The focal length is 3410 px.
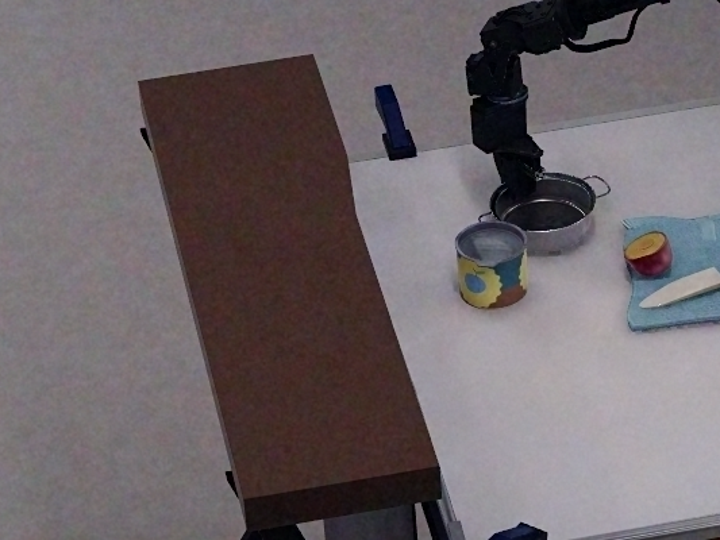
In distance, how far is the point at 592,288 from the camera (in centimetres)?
312.4

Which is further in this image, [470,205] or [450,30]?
[450,30]

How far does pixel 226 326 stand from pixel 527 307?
0.33 m

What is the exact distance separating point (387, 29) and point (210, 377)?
2.07m

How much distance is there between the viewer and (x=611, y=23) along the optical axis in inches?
192.22

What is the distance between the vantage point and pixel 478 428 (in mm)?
2968

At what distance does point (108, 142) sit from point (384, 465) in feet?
6.64

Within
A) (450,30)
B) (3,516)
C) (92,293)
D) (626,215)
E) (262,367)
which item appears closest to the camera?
(262,367)

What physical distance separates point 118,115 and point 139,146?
0.09 meters

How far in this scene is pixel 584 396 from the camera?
9.827 ft

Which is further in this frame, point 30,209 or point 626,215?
point 30,209

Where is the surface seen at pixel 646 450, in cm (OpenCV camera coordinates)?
(24.6, 15.5, 292.9)

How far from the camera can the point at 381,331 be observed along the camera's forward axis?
289.9 centimetres

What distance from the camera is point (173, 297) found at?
441.0 cm

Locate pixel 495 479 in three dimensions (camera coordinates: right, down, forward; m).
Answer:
(0.115, 0.179, 2.910)

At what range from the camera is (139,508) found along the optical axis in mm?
4067

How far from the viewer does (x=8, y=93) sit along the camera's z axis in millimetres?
4835
